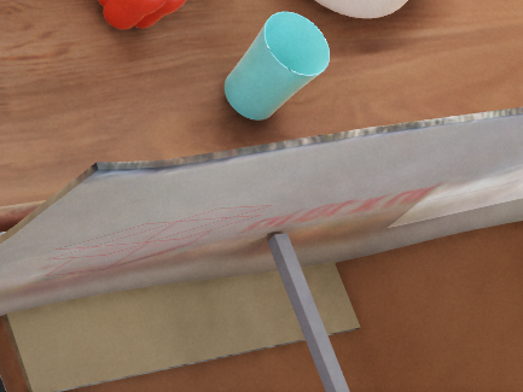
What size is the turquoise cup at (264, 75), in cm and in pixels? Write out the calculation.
Real size ≈ 7.7 cm
Endpoints: (233, 107), (315, 25)
Size in pixels = √((315 − 233)² + (107 − 25)²) = 116 px
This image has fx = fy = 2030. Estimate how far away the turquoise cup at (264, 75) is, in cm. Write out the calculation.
Distance from the camera = focal length × real size / size in pixels = 2030 × 7.7 / 116 = 134.8 cm
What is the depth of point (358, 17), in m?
1.446
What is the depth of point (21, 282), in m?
1.231
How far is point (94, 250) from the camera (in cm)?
120.8
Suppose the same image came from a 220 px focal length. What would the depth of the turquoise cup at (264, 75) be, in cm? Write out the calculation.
Distance from the camera = focal length × real size / size in pixels = 220 × 7.7 / 116 = 14.6 cm
